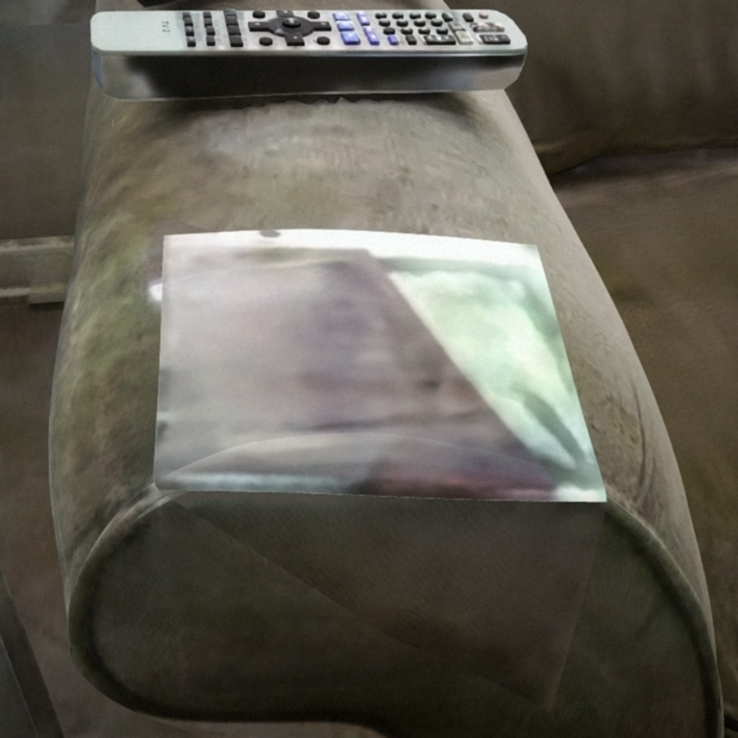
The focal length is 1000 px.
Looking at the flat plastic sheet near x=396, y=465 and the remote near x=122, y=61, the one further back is the remote.
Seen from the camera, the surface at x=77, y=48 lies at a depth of 4 ft.
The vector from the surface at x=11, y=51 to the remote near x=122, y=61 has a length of 3 ft.
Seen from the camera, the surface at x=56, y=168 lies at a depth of 5 ft.
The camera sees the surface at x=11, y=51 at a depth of 4 ft.
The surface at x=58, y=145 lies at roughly 5 ft from the camera.
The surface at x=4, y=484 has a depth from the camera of 4 ft.
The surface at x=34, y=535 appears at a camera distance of 4 ft.
